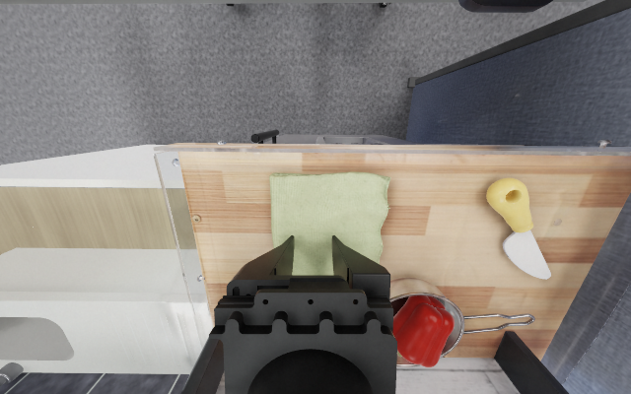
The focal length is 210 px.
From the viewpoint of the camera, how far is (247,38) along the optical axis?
0.655 m

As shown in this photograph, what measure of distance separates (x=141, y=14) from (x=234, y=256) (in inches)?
33.79

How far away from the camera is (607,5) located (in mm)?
229

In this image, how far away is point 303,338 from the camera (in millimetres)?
90

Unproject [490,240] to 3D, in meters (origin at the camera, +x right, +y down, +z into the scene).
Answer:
(0.168, 0.042, 0.205)

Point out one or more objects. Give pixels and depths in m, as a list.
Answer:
- knife (518, 207): 0.173 m

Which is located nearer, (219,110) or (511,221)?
(511,221)

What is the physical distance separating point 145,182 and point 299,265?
0.880 ft

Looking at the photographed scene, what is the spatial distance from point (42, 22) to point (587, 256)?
1313mm

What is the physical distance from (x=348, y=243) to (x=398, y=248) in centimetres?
5.4

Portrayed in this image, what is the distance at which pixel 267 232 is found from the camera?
0.203 meters

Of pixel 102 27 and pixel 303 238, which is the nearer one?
pixel 303 238

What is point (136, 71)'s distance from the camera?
2.249ft

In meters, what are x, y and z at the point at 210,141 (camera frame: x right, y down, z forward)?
(-0.374, -0.199, 0.759)

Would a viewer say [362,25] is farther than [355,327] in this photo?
Yes

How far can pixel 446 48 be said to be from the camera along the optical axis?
2.168ft

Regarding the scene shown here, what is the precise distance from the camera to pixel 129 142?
0.761 meters

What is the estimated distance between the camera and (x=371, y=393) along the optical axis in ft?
0.282
